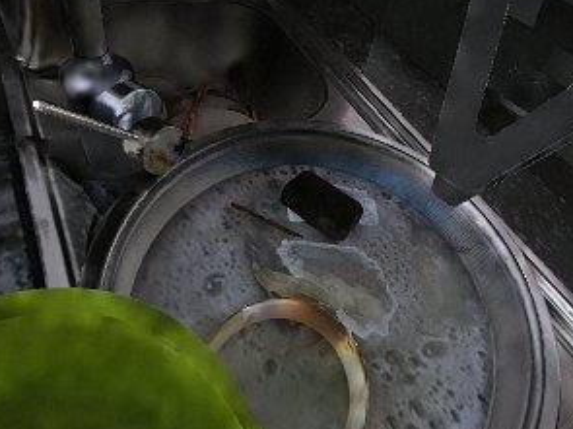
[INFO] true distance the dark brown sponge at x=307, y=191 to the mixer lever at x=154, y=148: 6 inches
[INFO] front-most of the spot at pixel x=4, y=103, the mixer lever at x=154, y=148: the mixer lever at x=154, y=148
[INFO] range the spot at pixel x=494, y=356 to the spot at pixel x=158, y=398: 11 inches
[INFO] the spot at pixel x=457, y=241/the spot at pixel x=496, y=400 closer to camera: the spot at pixel x=496, y=400
